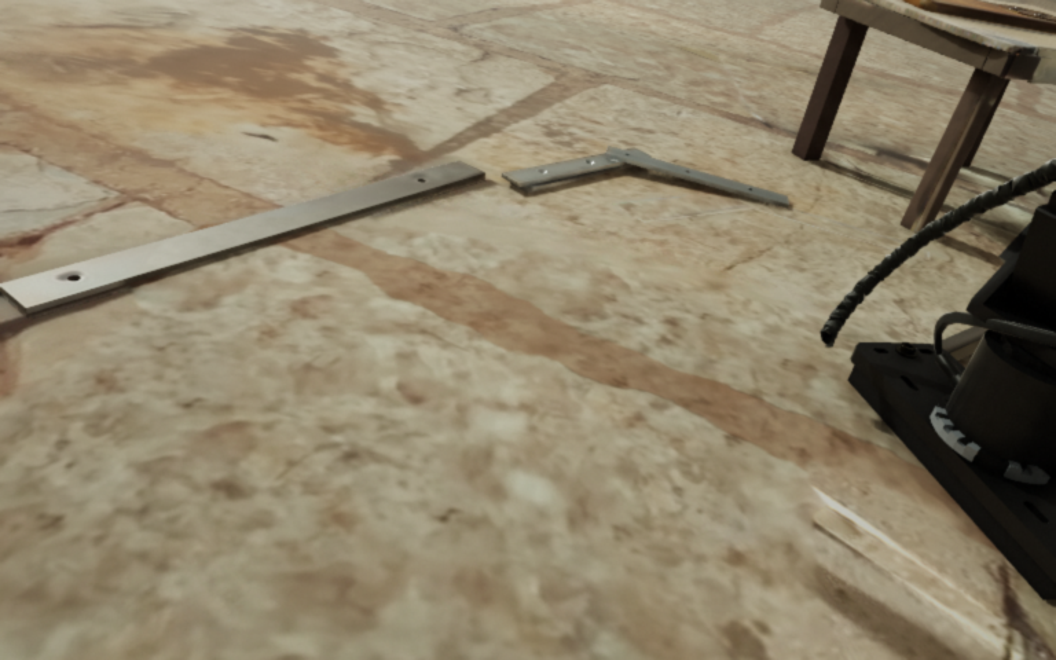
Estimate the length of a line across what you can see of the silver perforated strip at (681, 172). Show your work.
Physical size: about 18.3 cm
Edges: (606, 151), (789, 202)
Apparent size = sqrt((789 - 606)^2 + (202 - 151)^2) = 190 px
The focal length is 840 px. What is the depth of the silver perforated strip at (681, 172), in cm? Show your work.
Distance = focal length * physical size / apparent size = 840 * 18.3 / 190 = 80.9 cm
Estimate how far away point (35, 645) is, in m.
0.300
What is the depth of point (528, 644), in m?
0.336
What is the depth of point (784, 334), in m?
0.592
